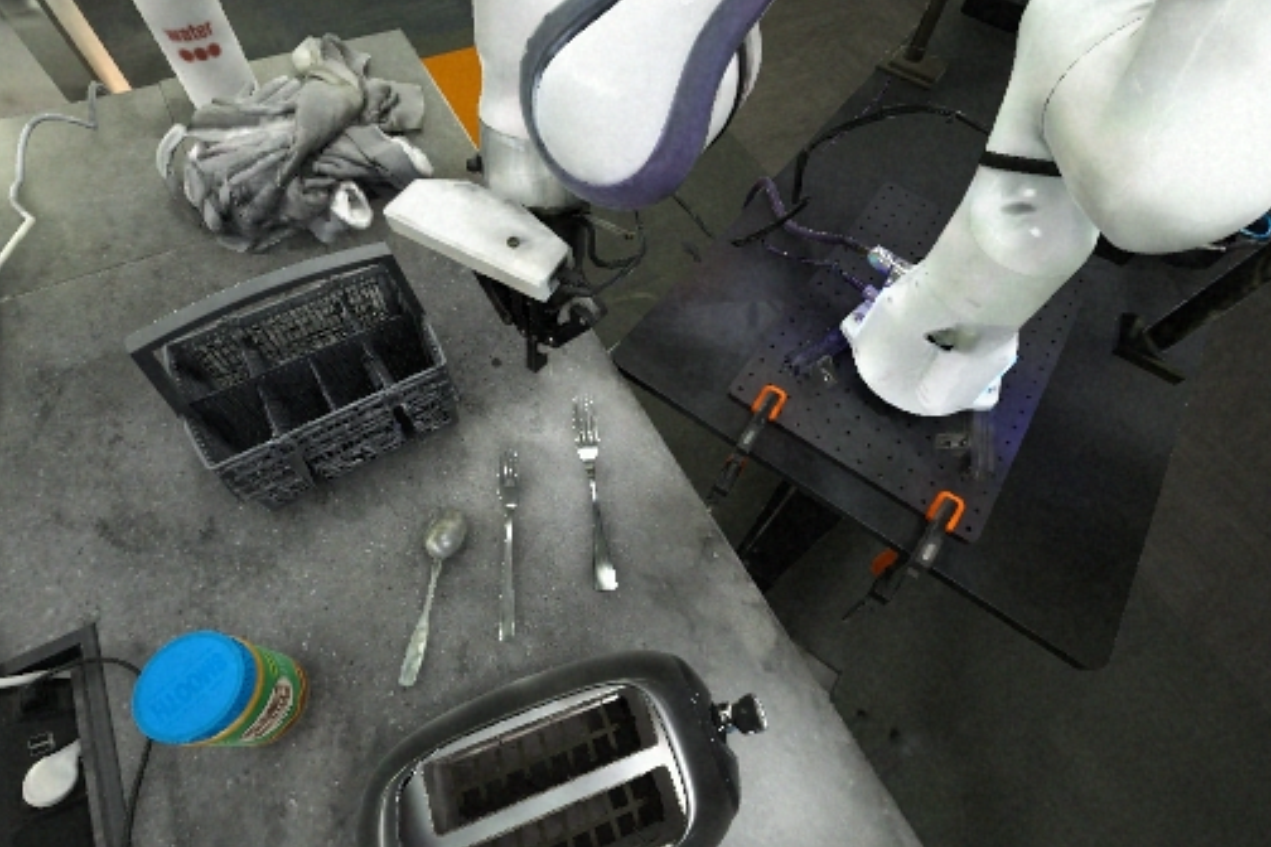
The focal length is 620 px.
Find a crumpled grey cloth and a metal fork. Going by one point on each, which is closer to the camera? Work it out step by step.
Crumpled grey cloth: pixel (311, 144), depth ≈ 76.5 cm
Metal fork: pixel (510, 500), depth ≈ 64.3 cm
Compare the depths: 64.3 < 76.5
Answer: metal fork
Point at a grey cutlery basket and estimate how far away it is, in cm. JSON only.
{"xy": [291, 386], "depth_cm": 59.7}
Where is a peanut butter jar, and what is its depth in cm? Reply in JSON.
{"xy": [266, 727], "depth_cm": 48.3}
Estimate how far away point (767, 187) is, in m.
0.89
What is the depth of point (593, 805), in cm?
47.4
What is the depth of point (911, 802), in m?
1.37
